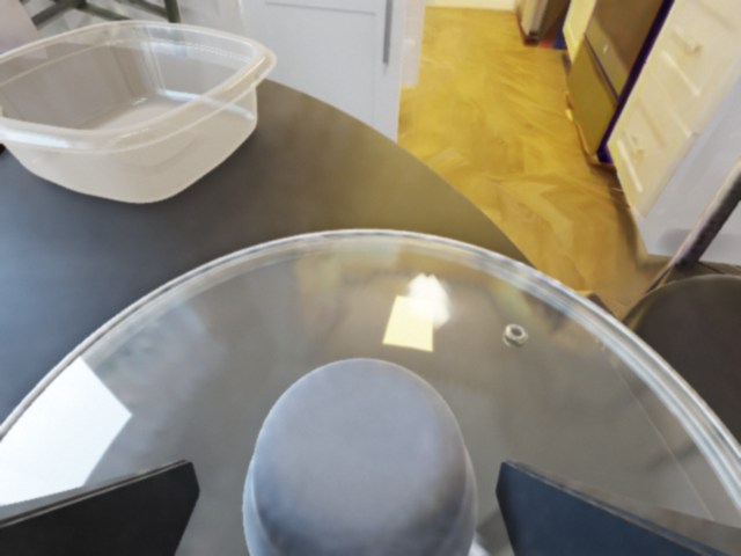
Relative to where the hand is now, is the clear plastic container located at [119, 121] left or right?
left

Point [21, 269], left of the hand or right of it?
left

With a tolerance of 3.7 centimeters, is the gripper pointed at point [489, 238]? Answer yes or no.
no

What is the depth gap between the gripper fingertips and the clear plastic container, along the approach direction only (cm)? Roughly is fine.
28 centimeters

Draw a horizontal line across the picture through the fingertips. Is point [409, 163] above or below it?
above

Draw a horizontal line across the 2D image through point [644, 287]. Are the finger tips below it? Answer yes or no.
yes

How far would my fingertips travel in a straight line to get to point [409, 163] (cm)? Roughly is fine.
23 centimeters

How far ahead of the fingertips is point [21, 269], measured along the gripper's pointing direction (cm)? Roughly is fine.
13 centimeters

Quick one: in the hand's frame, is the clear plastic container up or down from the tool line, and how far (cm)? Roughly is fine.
up by 6 centimeters

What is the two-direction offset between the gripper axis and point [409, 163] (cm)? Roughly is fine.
right by 3 centimeters, up by 3 centimeters

